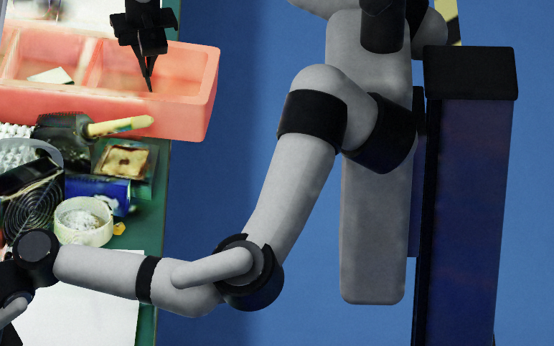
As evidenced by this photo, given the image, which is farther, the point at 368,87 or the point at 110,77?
the point at 110,77

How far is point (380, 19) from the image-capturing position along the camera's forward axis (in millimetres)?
3710

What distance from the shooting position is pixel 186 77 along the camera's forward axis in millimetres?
4477

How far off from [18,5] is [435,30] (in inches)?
38.47

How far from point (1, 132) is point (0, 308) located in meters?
0.750

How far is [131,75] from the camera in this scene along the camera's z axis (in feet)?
14.719

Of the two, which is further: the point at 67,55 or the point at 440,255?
the point at 67,55

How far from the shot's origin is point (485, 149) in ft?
12.519

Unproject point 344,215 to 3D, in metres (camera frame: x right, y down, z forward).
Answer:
(0.096, 0.060, 3.863)

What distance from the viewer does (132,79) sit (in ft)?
14.693

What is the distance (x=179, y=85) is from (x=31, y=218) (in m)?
0.433

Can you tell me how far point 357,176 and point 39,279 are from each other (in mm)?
487

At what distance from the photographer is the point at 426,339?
4.033 m

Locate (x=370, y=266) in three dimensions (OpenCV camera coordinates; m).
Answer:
(0.133, 0.133, 3.901)

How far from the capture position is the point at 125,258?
11.701ft

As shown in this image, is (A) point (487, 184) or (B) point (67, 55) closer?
(A) point (487, 184)

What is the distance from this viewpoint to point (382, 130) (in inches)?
142.51
